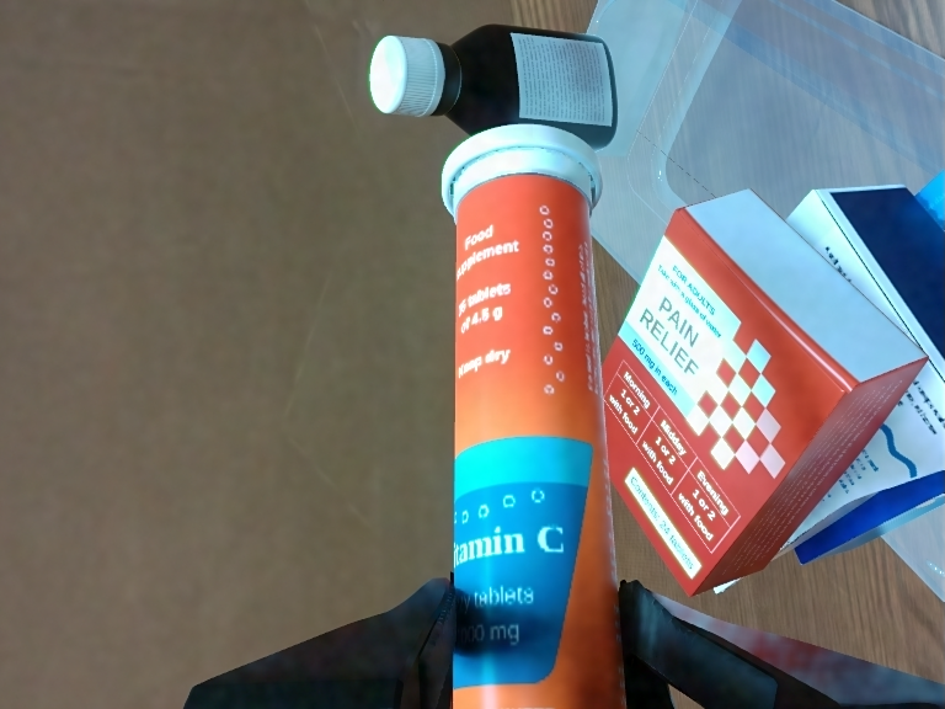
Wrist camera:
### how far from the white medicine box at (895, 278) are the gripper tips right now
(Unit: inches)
5.1

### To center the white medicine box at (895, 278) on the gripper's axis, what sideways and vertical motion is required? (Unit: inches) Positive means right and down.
[3.7, -1.9]

